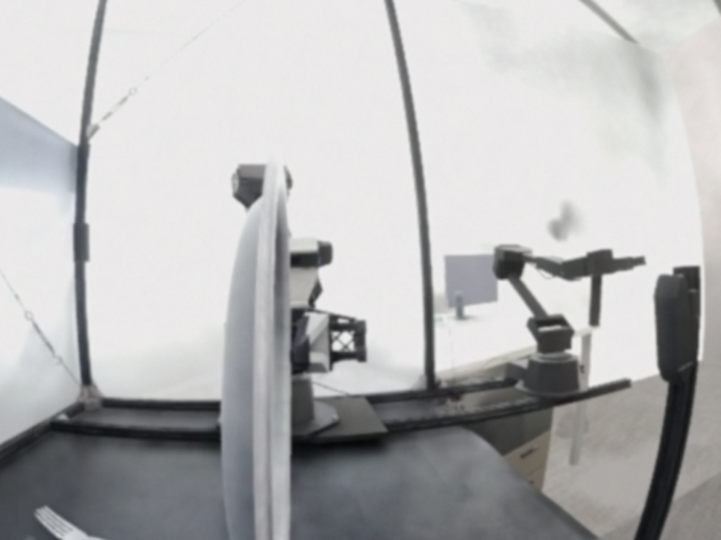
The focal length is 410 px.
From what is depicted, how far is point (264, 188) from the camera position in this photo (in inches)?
5.01

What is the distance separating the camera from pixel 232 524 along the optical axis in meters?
0.11

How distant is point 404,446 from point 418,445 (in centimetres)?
2.2

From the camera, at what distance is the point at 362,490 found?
18.09 inches

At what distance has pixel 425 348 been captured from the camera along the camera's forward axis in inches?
33.59

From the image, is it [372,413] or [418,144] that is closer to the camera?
[372,413]

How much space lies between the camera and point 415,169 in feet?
2.78

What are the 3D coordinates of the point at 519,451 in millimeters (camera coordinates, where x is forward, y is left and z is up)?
(1397, -639, -677)

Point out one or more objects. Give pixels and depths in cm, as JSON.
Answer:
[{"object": "fork", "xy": [76, 539], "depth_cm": 27.3}, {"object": "plate", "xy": [249, 328], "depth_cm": 12.0}]

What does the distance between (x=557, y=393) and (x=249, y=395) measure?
77.3 centimetres

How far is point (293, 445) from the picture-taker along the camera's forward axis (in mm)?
606

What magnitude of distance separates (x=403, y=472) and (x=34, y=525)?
463mm

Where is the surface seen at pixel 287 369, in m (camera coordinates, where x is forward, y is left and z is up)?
(0.330, 0.059, -0.083)

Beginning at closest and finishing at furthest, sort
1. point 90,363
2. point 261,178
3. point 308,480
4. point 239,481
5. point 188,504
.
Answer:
point 239,481, point 188,504, point 308,480, point 261,178, point 90,363

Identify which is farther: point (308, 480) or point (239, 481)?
point (308, 480)

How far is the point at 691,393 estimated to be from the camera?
259mm

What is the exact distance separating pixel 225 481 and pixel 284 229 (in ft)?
0.62

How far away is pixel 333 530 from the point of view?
37.0cm
